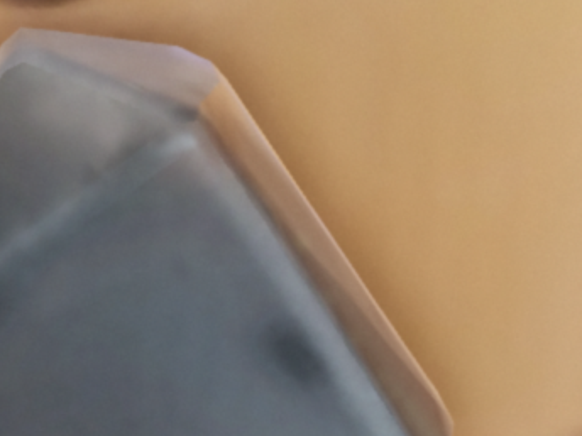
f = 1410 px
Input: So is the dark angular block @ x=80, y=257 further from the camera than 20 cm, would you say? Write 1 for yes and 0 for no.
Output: 0
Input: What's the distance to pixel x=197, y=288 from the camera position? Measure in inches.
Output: Pixel x=197, y=288 lies at roughly 4 in from the camera.
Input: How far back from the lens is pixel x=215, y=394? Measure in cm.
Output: Pixel x=215, y=394 appears at a camera distance of 10 cm.
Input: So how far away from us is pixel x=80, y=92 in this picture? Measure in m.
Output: From the lens, pixel x=80, y=92 is about 0.09 m away.
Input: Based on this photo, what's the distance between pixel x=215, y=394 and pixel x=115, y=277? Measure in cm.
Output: The distance from pixel x=215, y=394 to pixel x=115, y=277 is 1 cm.
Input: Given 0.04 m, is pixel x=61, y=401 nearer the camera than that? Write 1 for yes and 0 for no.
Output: 0
